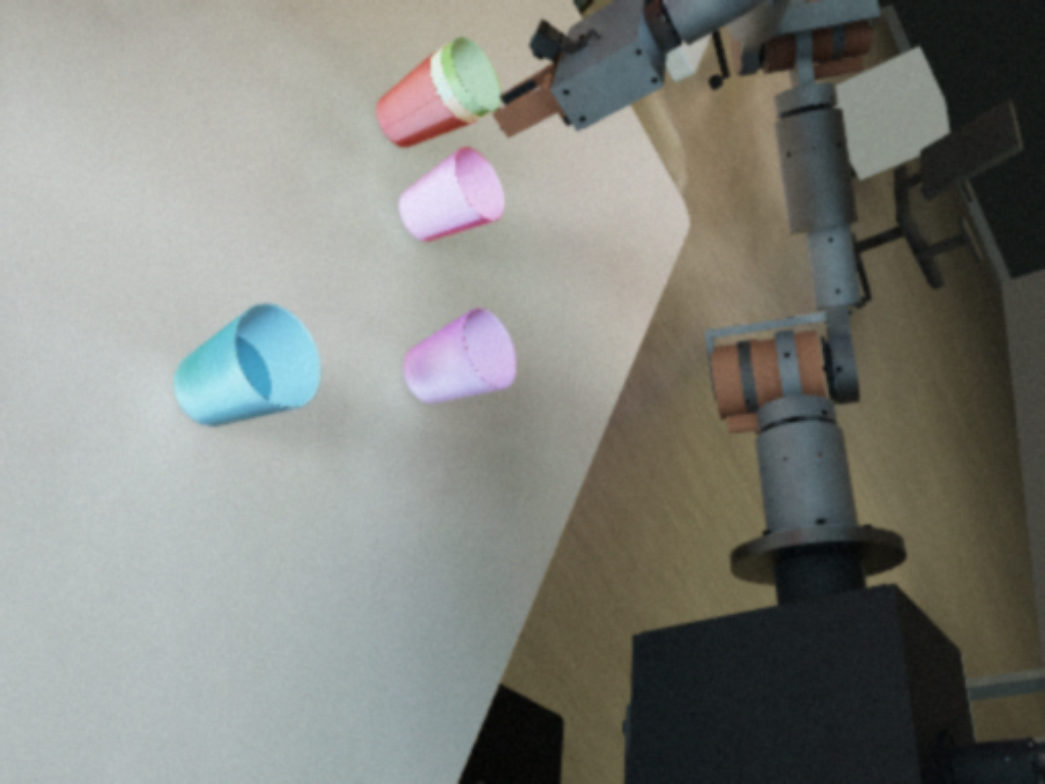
Edge to edge, how wide is the purple plastic cup near 486,360?
6.4 centimeters.
How much jaw opening does the pink plastic cup near 474,180 require?
6.5 centimeters.
How wide should I open the fingers to get around the blue plastic cup near 270,376?
9.9 centimeters.
What's the real length of the purple plastic cup near 486,360, longest dimension?
10.2 centimeters.
